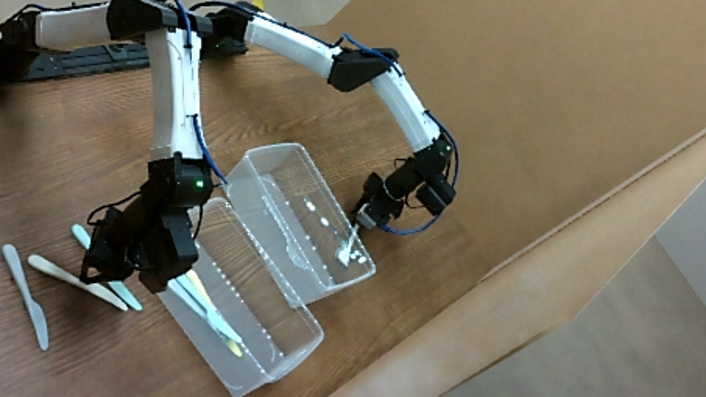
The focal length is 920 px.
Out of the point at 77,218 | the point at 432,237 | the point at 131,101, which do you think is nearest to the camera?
the point at 77,218

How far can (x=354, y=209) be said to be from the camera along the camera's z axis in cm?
202.3

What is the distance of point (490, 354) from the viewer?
615 millimetres

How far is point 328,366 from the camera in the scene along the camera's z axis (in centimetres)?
172.8

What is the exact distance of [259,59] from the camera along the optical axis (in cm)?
213.6

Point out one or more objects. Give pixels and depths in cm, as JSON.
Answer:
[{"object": "white plastic knife", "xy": [98, 288], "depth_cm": 145.9}, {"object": "clear plastic container", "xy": [245, 302], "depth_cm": 166.3}]

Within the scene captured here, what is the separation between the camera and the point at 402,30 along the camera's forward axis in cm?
233.9

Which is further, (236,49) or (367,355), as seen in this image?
(236,49)

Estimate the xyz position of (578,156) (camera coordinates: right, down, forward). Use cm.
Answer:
(54.1, -10.1, 217.1)

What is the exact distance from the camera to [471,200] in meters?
2.339

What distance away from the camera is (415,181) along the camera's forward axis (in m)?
1.929

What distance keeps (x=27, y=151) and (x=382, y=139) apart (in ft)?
3.325

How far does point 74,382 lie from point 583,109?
1326mm

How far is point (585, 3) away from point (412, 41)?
0.458m

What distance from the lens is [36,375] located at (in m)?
1.311

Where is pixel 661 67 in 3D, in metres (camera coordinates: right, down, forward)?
(0.696, -0.295, 2.033)

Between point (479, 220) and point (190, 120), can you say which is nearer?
point (190, 120)

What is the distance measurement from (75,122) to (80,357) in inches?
17.91
